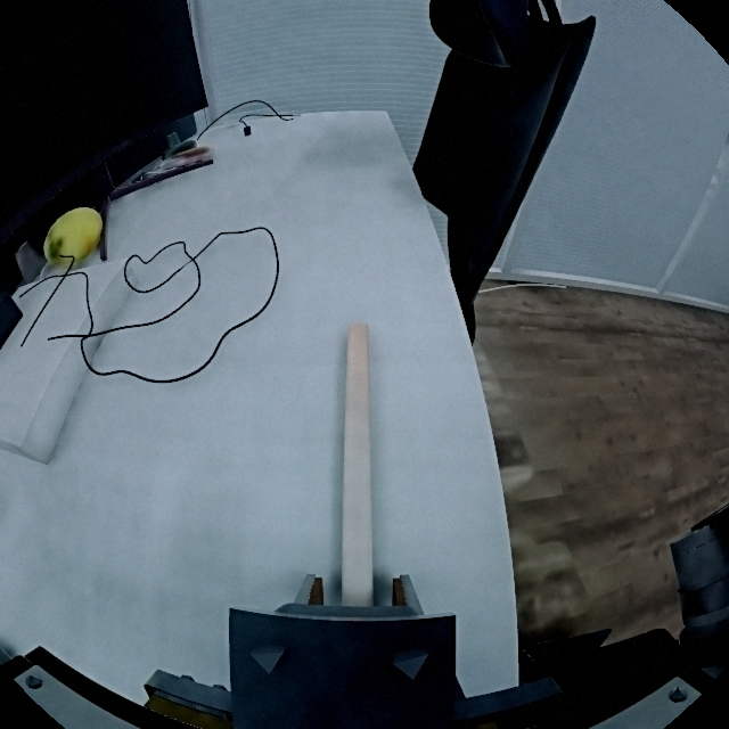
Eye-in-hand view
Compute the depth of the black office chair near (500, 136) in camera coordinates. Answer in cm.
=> 35.8 cm
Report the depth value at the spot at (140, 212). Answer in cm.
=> 38.2 cm
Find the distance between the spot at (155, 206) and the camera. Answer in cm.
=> 38.7 cm
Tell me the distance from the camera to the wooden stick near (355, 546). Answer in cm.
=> 12.4 cm
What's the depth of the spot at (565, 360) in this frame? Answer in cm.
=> 115.6 cm
